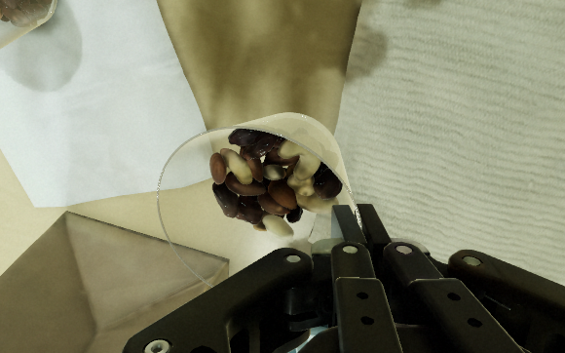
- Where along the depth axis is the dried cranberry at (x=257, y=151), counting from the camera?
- 17.7 cm.
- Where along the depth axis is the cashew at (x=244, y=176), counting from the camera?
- 19.0 cm.
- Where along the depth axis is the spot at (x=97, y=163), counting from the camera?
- 34.2 cm.
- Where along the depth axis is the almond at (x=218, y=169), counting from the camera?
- 18.6 cm.
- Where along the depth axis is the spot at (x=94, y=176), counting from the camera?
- 35.1 cm.
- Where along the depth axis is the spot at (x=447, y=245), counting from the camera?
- 29.6 cm.
